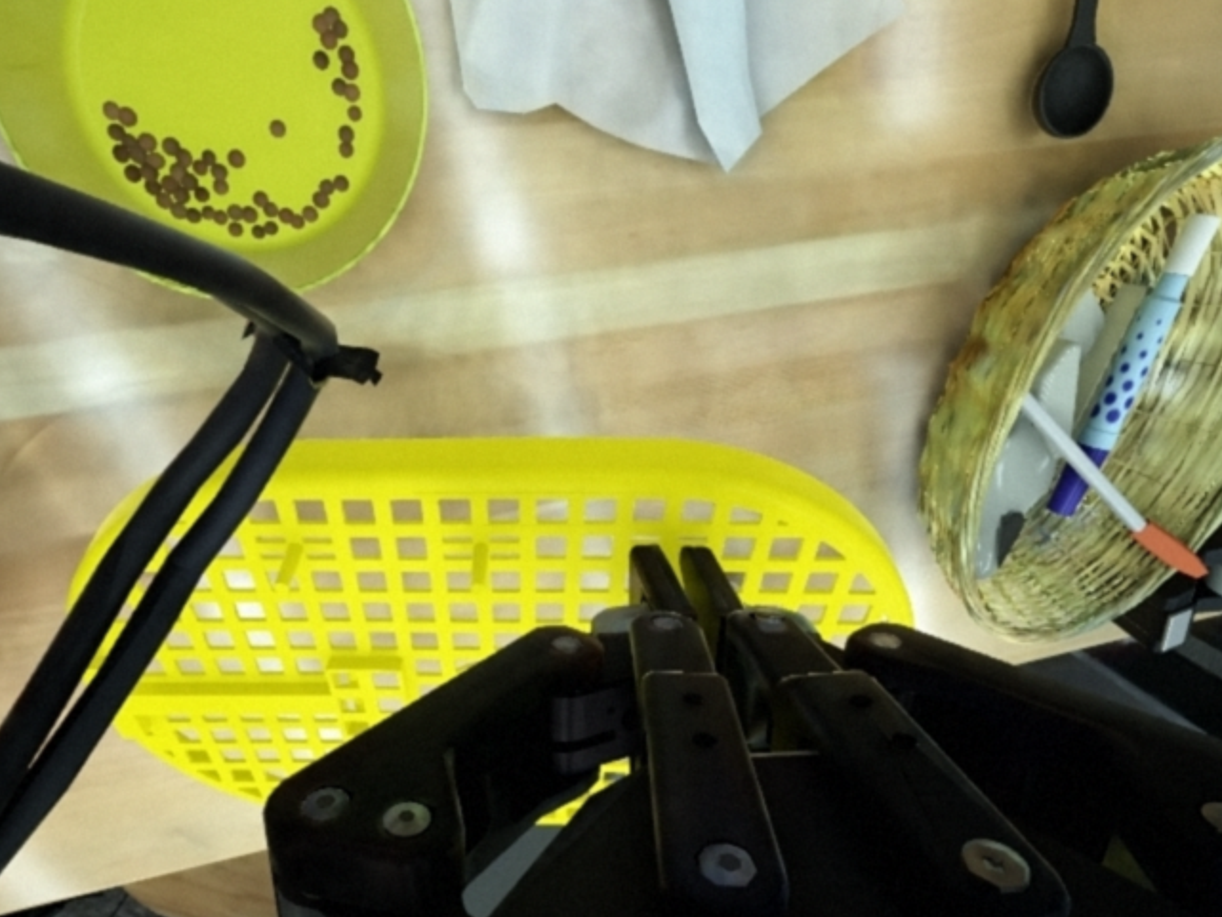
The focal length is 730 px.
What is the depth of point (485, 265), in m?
0.290
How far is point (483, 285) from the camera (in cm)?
29.3
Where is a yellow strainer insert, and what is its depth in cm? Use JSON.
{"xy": [155, 692], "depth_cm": 20.0}
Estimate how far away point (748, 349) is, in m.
0.333
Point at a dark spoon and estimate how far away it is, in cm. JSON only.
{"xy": [1068, 96], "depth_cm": 30.8}
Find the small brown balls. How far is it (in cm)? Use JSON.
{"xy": [132, 170], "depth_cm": 24.4}
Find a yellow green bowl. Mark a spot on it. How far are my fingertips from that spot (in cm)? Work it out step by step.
Where the fingertips would meet: at (666, 586), depth ≈ 17.1 cm
Yellow green bowl: at (227, 35), depth ≈ 23.6 cm
Ahead = object depth − fingertip depth = 23.6 − 17.1 = 6.5 cm
Right of the fingertips ≈ -12.8 cm
Down from the fingertips ≈ -17.2 cm
Total distance = √(ahead² + right² + down²) = √(6.5² + (-12.8)² + (-17.2)²) = 22.4 cm
